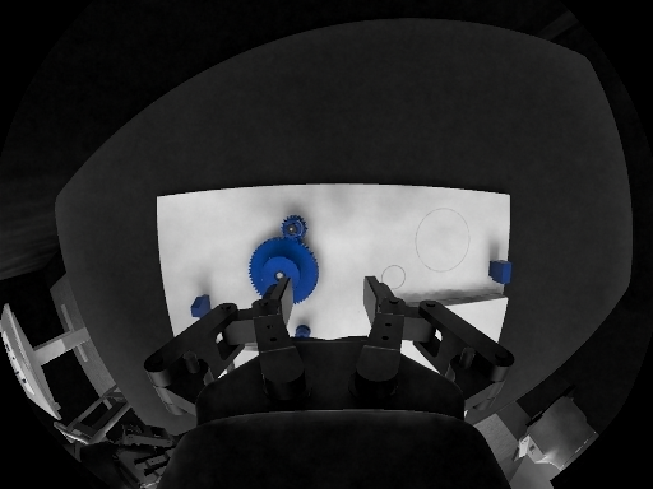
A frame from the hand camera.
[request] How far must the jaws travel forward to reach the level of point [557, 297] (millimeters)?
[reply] About 52 mm
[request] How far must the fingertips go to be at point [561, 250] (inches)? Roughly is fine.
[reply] About 13 in
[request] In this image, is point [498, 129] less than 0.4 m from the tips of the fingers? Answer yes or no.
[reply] Yes
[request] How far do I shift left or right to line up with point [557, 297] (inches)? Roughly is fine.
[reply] 14 in to the right
